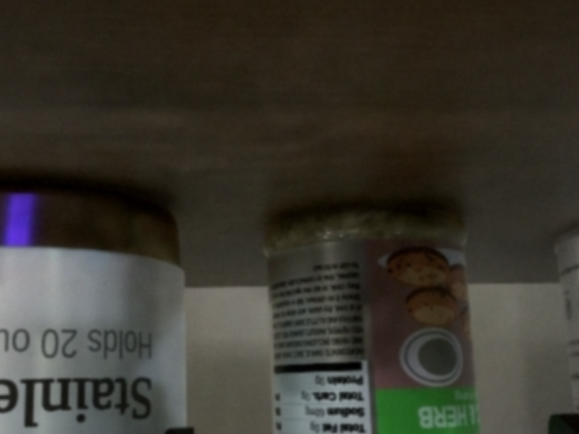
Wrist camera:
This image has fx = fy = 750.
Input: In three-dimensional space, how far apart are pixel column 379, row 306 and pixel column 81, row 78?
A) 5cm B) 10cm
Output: B
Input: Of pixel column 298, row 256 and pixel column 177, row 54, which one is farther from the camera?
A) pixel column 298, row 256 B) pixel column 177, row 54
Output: A
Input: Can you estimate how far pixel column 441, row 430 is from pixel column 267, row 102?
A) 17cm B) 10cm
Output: B
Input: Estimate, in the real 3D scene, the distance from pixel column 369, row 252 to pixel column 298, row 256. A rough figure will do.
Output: 2cm.
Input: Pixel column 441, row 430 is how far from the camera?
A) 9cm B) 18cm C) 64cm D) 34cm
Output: B
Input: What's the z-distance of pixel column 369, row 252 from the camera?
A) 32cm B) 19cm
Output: B
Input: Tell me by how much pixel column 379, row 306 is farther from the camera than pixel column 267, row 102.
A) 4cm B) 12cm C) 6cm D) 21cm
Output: C
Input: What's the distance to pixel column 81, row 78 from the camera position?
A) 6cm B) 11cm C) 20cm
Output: B
